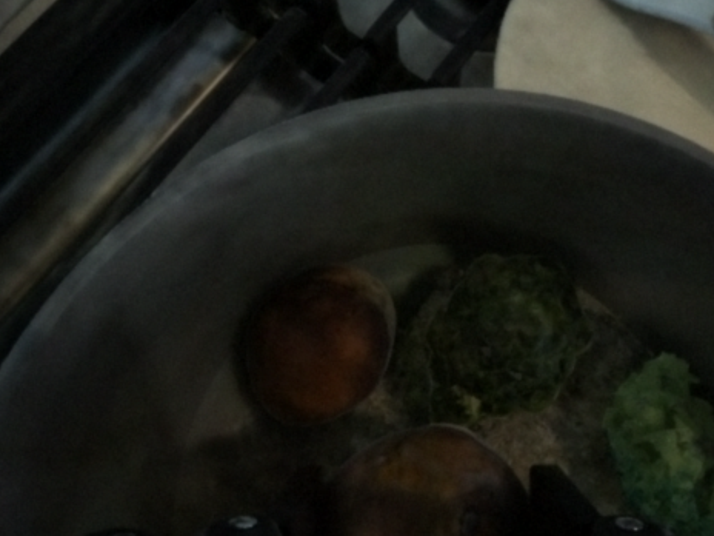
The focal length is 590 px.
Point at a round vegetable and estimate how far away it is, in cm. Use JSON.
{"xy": [337, 350], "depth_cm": 17.8}
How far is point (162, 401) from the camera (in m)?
0.185
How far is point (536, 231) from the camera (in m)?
0.206
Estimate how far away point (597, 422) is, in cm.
19.8
